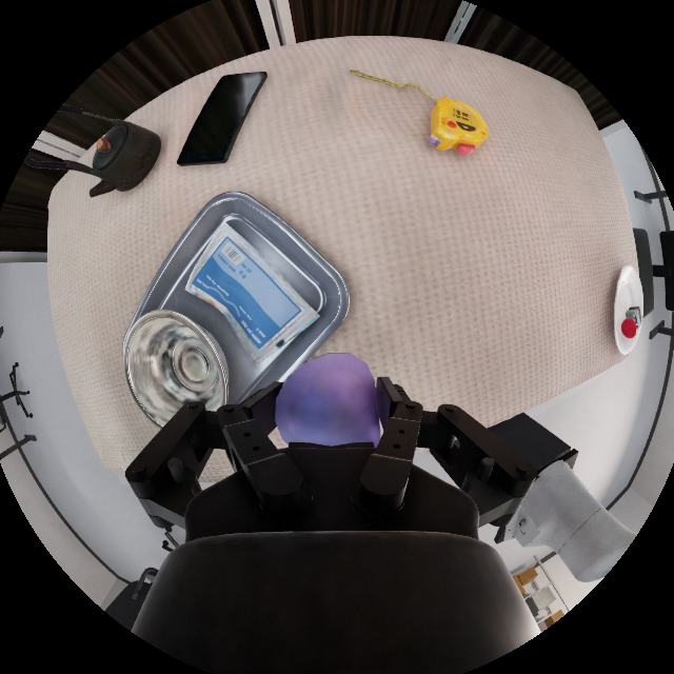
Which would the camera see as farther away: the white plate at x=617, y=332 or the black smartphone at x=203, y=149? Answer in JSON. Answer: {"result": "white plate"}
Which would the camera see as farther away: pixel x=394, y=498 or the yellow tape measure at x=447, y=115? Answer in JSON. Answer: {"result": "yellow tape measure at x=447, y=115"}
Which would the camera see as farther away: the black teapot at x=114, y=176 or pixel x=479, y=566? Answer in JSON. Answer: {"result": "black teapot at x=114, y=176"}
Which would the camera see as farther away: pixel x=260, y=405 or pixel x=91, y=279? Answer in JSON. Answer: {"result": "pixel x=91, y=279"}
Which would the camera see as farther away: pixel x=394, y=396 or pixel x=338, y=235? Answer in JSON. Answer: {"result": "pixel x=338, y=235"}
